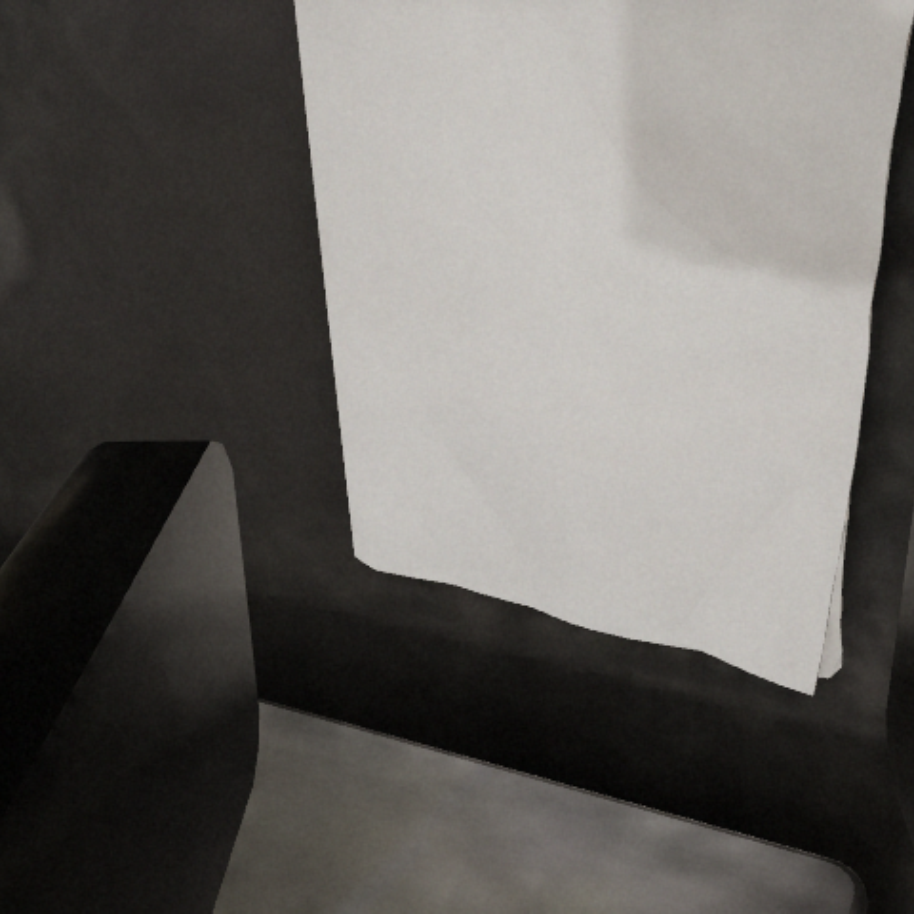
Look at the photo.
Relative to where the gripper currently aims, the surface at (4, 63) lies 3.1 inches to the left and 0.5 inches up.
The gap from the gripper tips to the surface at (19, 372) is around 6.6 inches.
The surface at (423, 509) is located 4.5 inches from the end effector's fingertips.
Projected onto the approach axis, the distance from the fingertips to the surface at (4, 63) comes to 4.9 inches.
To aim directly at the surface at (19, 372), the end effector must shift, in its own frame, down.
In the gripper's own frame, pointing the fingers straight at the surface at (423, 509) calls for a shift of 0.8 inches to the left and 1.8 inches down.
